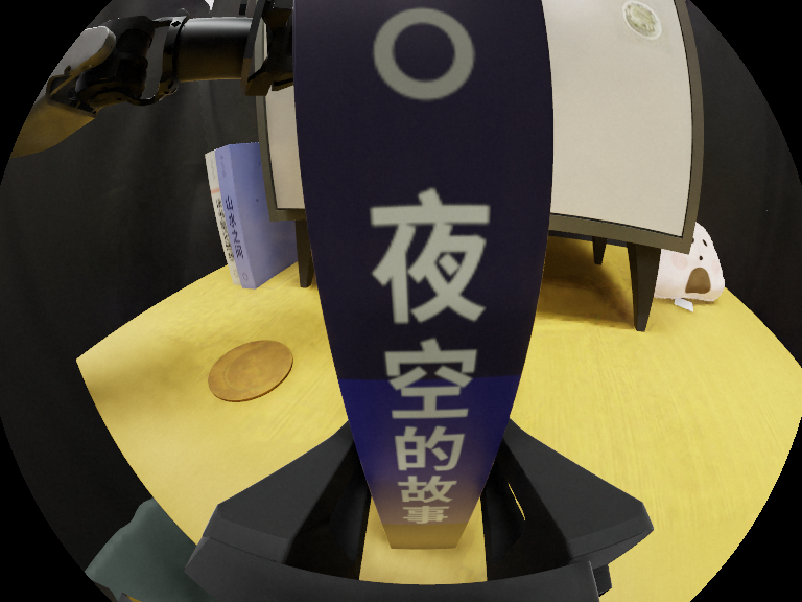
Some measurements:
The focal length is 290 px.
1. What is the forward (approach-axis) distance from the jaw tips to the brown coaster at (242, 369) (centimetres)?
Approx. 12.2 centimetres
2. How far must I translate sideways so my jaws align with the brown coaster (centimetres)?
18.6 centimetres left
